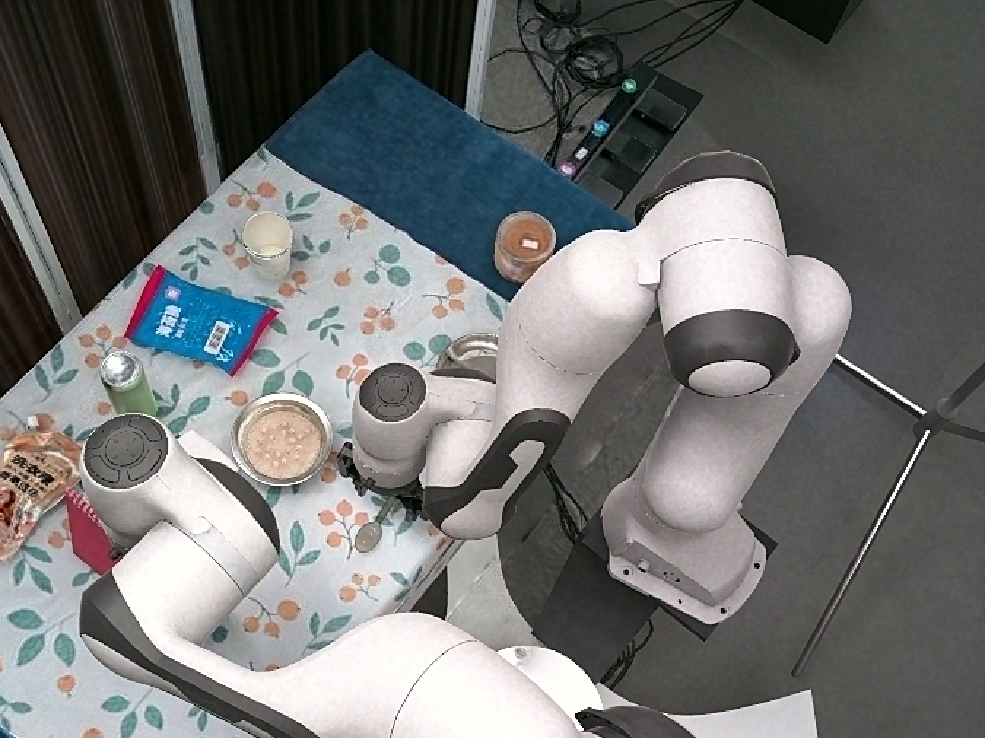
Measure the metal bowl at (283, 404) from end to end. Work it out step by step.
Physical span ≈ 13.6 cm
Edge pixels: (230, 439), (333, 439)
Span in the image = 333 - 230 = 103 px
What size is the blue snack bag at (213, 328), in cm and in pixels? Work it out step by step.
Physical span ≈ 17.8 cm
Edge pixels: (138, 300), (255, 344)
Span in the image = sqrt((255 - 138)^2 + (344 - 300)^2) = 125 px
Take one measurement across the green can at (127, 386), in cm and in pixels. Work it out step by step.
Physical span ≈ 5.4 cm
Edge pixels: (106, 394), (147, 380)
Span in the image = sqrt((147 - 106)^2 + (394 - 380)^2) = 43 px
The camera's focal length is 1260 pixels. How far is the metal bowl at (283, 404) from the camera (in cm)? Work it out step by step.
Distance from the camera = focal length * physical span / span in the image = 1260 * 13.6 / 103 = 166.4 cm
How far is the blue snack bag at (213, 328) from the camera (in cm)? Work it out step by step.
Distance from the camera = focal length * physical span / span in the image = 1260 * 17.8 / 125 = 179.4 cm
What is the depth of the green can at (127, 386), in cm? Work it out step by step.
Distance from the camera = focal length * physical span / span in the image = 1260 * 5.4 / 43 = 158.2 cm
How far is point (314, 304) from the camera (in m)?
1.795
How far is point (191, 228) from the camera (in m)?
1.833
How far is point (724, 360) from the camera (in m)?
1.011
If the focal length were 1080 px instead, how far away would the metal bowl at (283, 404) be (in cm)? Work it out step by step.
Distance from the camera = focal length * physical span / span in the image = 1080 * 13.6 / 103 = 142.6 cm
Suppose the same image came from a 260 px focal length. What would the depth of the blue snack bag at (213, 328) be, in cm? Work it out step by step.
Distance from the camera = focal length * physical span / span in the image = 260 * 17.8 / 125 = 37.0 cm
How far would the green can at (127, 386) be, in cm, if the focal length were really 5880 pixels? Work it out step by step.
Distance from the camera = focal length * physical span / span in the image = 5880 * 5.4 / 43 = 738.4 cm
